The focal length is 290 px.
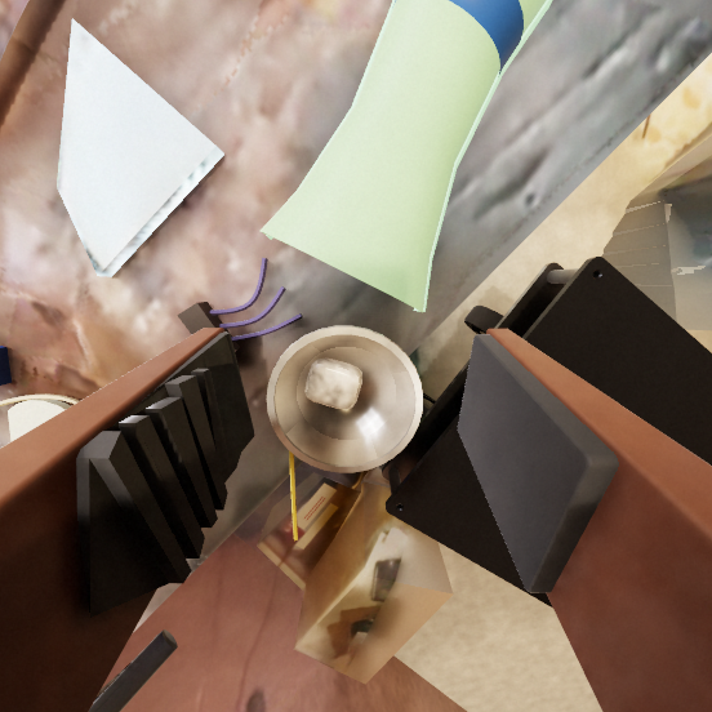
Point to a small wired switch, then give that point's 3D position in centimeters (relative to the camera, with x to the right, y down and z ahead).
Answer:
[200, 317], at (-3.7, -0.9, 7.3)

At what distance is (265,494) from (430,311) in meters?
0.074

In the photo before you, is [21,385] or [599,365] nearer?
[21,385]

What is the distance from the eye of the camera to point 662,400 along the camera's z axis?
402 millimetres

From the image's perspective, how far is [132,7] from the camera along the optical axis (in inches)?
2.58

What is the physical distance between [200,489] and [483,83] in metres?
0.091

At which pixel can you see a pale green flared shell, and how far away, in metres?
[396, 147], 0.058 metres

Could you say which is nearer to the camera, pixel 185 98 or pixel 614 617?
pixel 614 617

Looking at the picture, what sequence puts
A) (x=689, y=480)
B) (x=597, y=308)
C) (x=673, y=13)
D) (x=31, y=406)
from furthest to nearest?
1. (x=597, y=308)
2. (x=31, y=406)
3. (x=673, y=13)
4. (x=689, y=480)

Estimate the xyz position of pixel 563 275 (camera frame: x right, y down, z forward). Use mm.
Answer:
(306, -115, 419)

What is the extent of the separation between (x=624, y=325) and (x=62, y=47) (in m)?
0.531

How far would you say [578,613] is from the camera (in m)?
0.032

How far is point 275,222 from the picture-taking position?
0.063m

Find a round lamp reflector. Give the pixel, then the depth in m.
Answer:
[339,390], 0.073 m

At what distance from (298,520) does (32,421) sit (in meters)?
0.807

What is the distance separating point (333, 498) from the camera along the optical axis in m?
0.777

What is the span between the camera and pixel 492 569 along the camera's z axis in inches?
18.67

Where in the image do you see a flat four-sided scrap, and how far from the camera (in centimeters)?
[119, 177], 6.8 centimeters

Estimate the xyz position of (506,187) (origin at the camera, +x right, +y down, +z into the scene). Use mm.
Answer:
(36, -40, 70)

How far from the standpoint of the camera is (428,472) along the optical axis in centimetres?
43.7

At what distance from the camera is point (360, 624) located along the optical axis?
1.914ft
